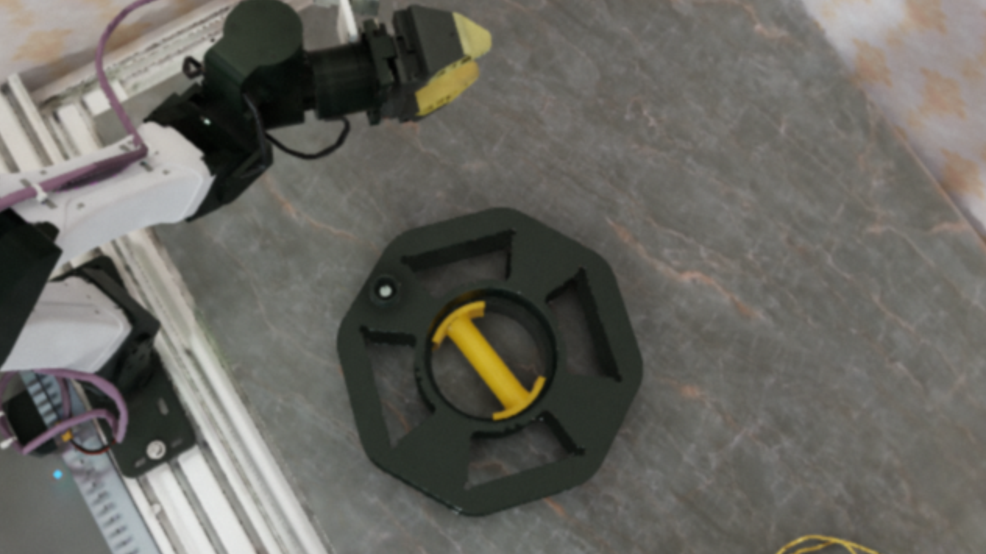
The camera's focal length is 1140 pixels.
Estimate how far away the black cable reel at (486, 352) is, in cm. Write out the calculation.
Real span: about 25.8 cm
Opposite edges: (446, 220), (532, 500)
Apparent span = sqrt((532 - 446)^2 + (500 - 220)^2) = 293 px
Distance = focal length * real span / apparent span = 1140 * 25.8 / 293 = 100.4 cm
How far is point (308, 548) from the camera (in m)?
1.03
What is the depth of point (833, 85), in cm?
120.4
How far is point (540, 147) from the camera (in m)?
1.16
